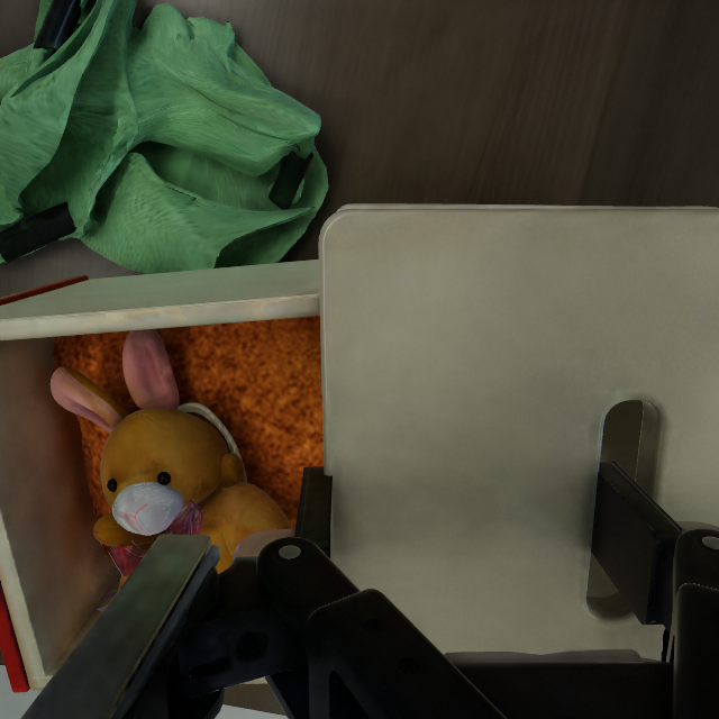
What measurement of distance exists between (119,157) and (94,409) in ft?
0.462

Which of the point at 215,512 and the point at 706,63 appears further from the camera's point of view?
the point at 706,63

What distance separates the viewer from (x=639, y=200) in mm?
305

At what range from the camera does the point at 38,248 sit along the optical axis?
0.307 m

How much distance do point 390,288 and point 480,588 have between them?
0.264ft

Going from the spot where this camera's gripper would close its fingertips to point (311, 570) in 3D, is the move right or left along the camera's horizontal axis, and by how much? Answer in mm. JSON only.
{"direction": "left", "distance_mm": 34}

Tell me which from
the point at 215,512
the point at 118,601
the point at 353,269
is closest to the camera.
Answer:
the point at 118,601

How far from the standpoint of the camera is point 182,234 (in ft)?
0.908

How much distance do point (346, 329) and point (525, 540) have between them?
7.0cm

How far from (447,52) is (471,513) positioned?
8.75 inches

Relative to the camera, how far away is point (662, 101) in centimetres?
29.3

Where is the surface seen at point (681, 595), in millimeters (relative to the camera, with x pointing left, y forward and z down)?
(-50, 97, 36)

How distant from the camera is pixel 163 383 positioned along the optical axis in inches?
7.40

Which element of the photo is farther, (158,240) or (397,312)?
(158,240)

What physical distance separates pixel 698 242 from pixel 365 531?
0.102 m

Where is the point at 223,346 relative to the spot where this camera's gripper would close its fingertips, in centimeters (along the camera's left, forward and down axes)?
(6.8, 2.7, -3.8)

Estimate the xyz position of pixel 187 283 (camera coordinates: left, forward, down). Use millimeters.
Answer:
(55, 201, -24)

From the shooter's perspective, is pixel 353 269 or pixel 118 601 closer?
pixel 118 601

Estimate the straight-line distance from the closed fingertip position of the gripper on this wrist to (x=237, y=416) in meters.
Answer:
0.072

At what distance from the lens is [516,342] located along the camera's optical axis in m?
0.144

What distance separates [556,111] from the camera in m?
0.294

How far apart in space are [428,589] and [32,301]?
14.3cm

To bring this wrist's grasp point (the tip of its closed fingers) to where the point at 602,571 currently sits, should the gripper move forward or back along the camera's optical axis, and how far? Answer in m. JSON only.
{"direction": "forward", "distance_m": 0.065}

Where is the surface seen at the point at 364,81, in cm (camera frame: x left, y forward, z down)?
(-0.2, 29.2, -12.8)

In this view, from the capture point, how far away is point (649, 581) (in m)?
0.128

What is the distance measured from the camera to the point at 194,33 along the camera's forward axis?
276 mm

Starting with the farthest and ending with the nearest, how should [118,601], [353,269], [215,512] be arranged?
[215,512], [353,269], [118,601]
